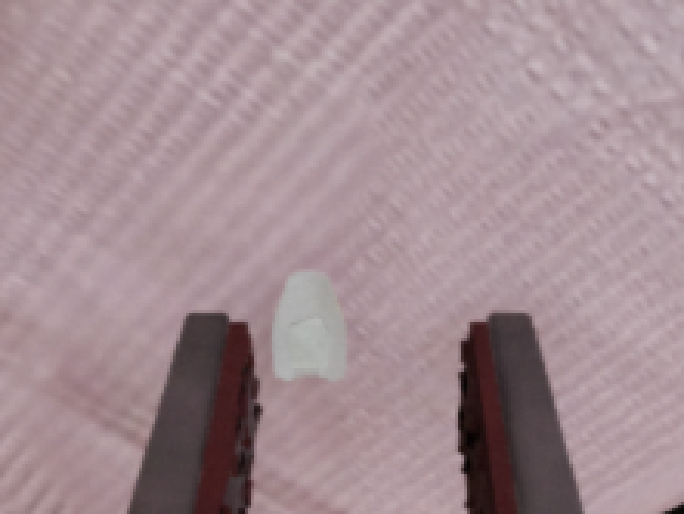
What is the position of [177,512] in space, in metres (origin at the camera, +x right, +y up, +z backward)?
(-0.016, -0.024, -0.086)

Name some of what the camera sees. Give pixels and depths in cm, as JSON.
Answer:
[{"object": "pale artificial nail", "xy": [301, 304], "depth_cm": 13.2}]

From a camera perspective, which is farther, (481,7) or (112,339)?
(112,339)

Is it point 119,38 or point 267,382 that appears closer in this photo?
point 119,38

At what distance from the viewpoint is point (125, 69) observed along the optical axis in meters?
0.114

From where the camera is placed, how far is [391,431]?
15.0 centimetres

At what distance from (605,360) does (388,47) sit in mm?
61

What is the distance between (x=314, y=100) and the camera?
116 millimetres

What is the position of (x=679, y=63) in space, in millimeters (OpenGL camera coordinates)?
(41, 24, -113)

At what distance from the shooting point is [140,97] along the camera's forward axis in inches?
4.59

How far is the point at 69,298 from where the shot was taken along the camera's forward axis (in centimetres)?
13.5

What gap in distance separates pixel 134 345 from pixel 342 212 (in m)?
0.040

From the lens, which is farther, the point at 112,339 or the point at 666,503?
the point at 666,503

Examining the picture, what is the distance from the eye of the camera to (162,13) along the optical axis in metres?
0.110

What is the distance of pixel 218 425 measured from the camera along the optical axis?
0.096 m

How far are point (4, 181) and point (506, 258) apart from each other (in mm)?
69

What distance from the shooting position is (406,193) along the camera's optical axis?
0.406 ft
